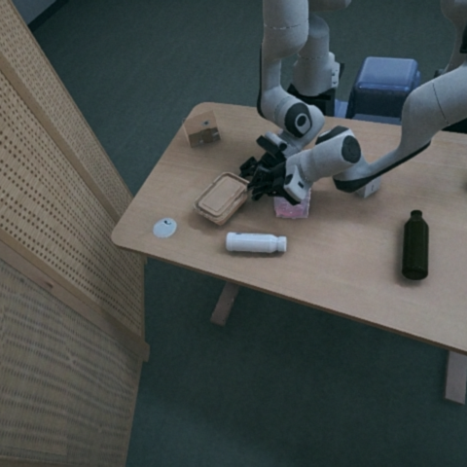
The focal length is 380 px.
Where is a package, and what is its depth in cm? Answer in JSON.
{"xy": [201, 125], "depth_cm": 132.7}
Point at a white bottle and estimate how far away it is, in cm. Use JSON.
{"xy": [241, 242], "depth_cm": 105.9}
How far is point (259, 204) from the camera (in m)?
1.185
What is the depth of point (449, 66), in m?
1.182
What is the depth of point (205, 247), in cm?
112.7
